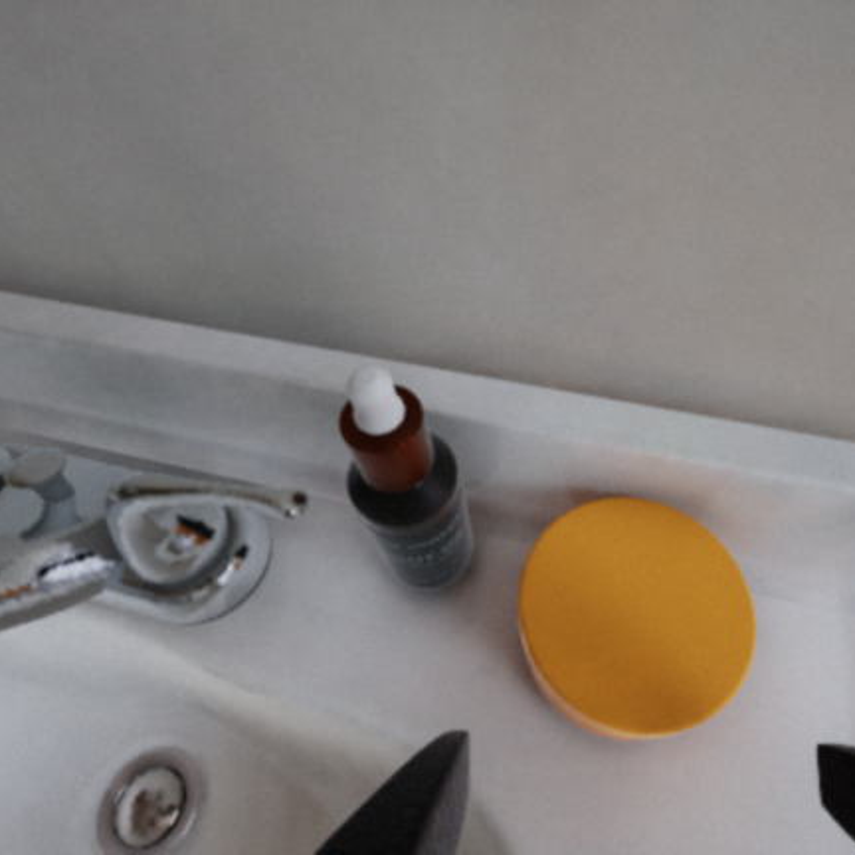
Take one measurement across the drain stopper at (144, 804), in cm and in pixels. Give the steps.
Actual span ≈ 3.4 cm
Opposite edges: (124, 789), (173, 826)
Span in pixels = sqrt((173 - 124)^2 + (826 - 789)^2) = 61 px
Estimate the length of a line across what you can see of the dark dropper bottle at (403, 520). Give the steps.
Actual span ≈ 3.2 cm
Opposite edges: (369, 534), (464, 496)
Span in pixels = sqrt((464 - 369)^2 + (534 - 496)^2) = 102 px
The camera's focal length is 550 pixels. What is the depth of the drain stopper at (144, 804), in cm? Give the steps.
Depth = focal length * actual span / span in pixels = 550 * 3.4 / 61 = 30.7 cm
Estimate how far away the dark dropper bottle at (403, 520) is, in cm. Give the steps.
Depth = focal length * actual span / span in pixels = 550 * 3.2 / 102 = 17.3 cm
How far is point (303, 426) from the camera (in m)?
0.22
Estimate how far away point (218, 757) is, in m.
0.30
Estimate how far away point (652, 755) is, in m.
0.19
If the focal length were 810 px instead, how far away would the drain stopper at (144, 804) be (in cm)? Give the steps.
Depth = focal length * actual span / span in pixels = 810 * 3.4 / 61 = 45.1 cm
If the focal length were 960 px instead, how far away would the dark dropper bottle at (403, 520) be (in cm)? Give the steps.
Depth = focal length * actual span / span in pixels = 960 * 3.2 / 102 = 30.1 cm
